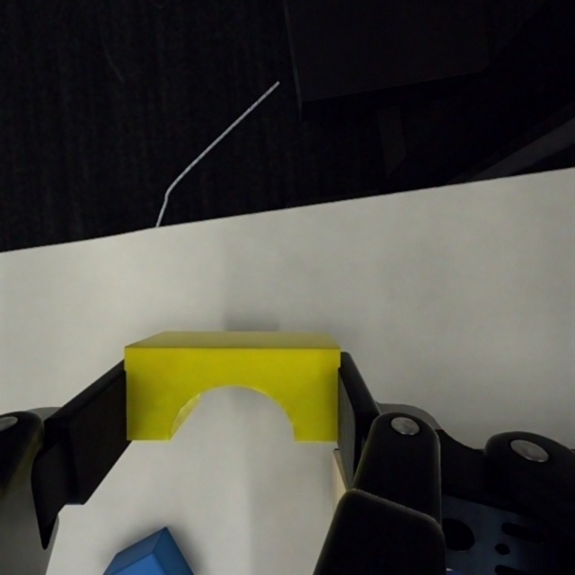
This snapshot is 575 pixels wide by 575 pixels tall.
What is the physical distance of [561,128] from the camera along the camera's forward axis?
206 millimetres

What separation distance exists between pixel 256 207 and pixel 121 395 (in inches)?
34.13

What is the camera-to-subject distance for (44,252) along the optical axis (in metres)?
0.145

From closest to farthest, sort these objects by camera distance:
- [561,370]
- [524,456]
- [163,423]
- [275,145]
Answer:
[524,456], [163,423], [561,370], [275,145]

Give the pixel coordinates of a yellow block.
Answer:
[301, 380]

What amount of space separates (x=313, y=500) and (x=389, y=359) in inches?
3.05

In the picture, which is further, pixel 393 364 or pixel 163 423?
pixel 393 364

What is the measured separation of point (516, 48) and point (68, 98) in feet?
3.715

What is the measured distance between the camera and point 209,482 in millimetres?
145

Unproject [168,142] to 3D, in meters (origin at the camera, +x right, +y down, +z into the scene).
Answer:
(-0.361, -0.440, 0.907)

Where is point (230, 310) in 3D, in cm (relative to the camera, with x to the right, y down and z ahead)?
(-2.7, 1.1, 14.3)

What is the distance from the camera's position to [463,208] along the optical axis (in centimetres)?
14.0

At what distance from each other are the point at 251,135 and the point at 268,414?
924mm

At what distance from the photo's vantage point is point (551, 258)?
139 mm

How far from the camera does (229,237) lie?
5.61 inches

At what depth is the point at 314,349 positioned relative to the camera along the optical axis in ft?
0.280

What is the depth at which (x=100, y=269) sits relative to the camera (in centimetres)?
14.4

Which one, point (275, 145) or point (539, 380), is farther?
point (275, 145)
